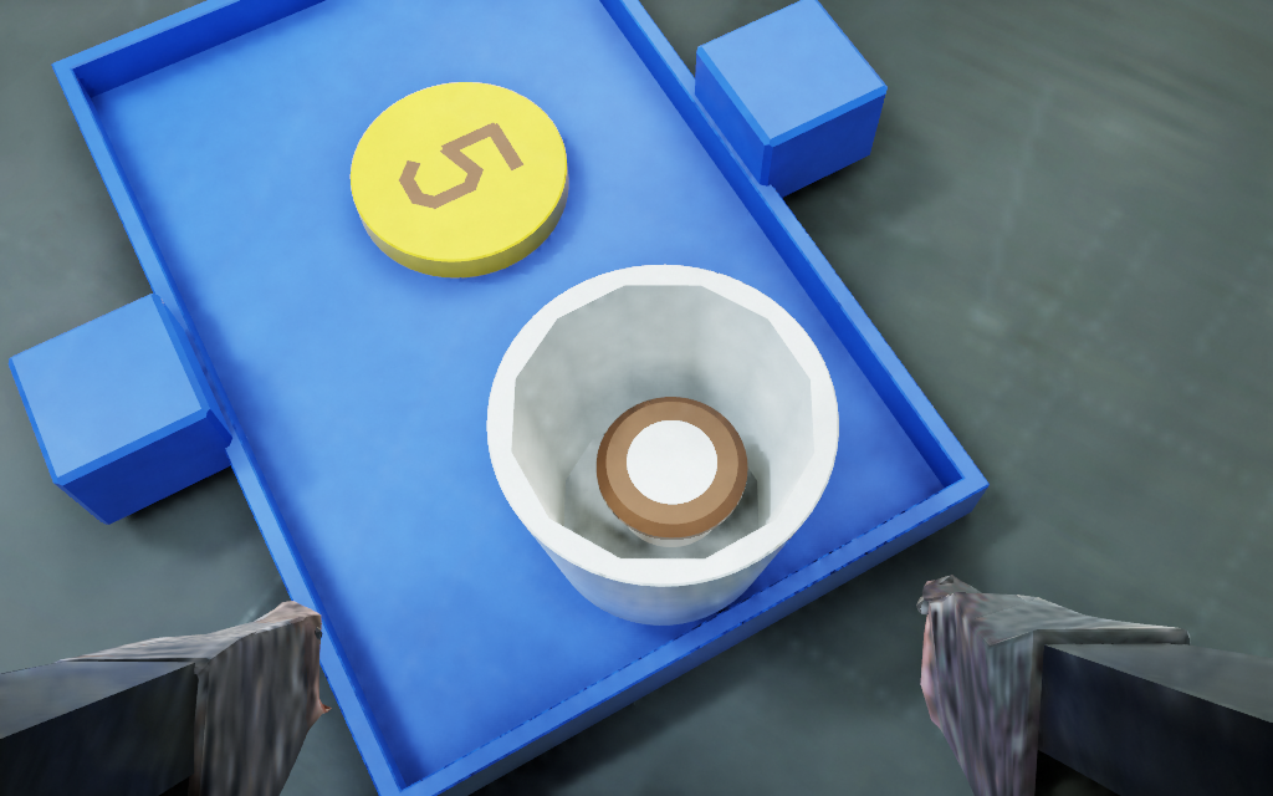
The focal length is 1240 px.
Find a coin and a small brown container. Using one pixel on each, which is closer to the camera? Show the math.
Coin: at (450, 142), depth ≈ 22.0 cm
Small brown container: at (653, 478), depth ≈ 17.8 cm
Depths: 17.8 < 22.0
Answer: small brown container
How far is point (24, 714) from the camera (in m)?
0.083
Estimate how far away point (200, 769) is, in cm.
10.5
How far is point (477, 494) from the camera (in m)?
0.199
